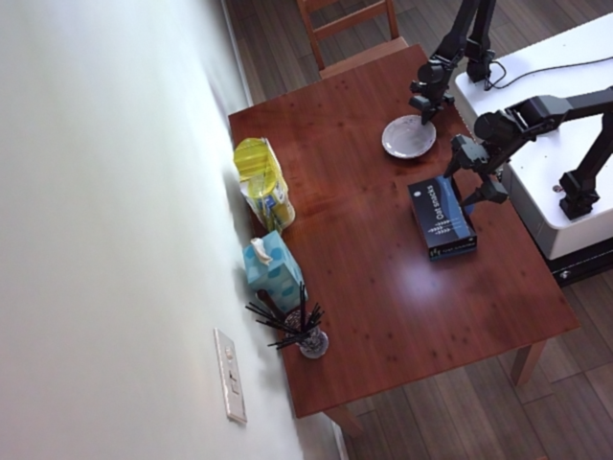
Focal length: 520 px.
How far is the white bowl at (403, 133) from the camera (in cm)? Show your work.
True size ≈ 15.1 cm
Edges: (391, 154), (421, 124)
Size in pixels = √((421 − 391)² + (154 − 124)²) = 42 px
Depth = focal length × true size / size in pixels = 520 × 15.1 / 42 = 187.0 cm
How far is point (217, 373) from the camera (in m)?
0.98
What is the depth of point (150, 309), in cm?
79.0
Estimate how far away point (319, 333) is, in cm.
141.0
